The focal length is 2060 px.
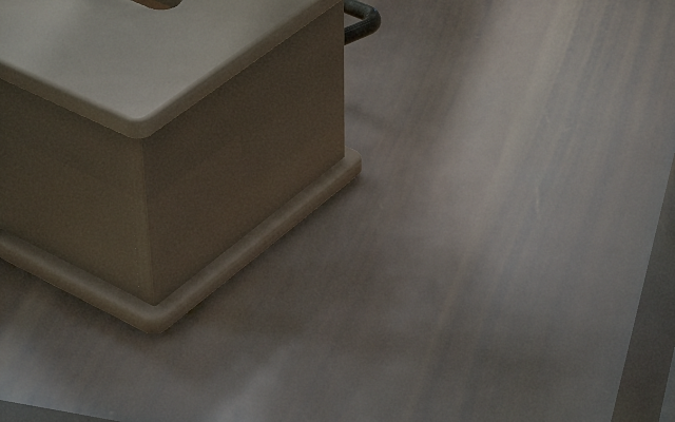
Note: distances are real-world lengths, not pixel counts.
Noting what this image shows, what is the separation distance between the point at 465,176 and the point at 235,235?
121 millimetres

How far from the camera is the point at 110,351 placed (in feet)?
2.811

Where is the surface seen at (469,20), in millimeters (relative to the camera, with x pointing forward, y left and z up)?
(1061, -68, 98)

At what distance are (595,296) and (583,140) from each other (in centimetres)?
11.6

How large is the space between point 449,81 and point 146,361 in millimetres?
247

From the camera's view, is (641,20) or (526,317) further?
(641,20)

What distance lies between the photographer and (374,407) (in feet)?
2.719

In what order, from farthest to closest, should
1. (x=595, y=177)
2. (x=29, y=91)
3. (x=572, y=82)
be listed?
(x=572, y=82), (x=595, y=177), (x=29, y=91)

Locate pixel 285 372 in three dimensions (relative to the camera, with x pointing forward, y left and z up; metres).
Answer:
(0.846, 0.021, -0.067)

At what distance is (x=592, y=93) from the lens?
1007 mm

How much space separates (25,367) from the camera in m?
0.849

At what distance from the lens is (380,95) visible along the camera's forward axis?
1007 millimetres

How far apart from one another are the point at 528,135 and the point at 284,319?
0.176m

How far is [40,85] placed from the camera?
2.691 ft

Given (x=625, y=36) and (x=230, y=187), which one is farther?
(x=625, y=36)

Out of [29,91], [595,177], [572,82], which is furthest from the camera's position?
[572,82]

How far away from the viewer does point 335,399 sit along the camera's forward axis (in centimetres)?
83.3

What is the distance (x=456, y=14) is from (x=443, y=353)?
267 millimetres

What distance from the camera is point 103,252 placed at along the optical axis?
0.868 m

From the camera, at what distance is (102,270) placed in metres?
0.875

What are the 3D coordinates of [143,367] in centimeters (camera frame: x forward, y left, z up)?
(84.9, 8.0, -6.5)

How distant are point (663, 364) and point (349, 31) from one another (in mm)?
220

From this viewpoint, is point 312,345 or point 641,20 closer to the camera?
point 312,345
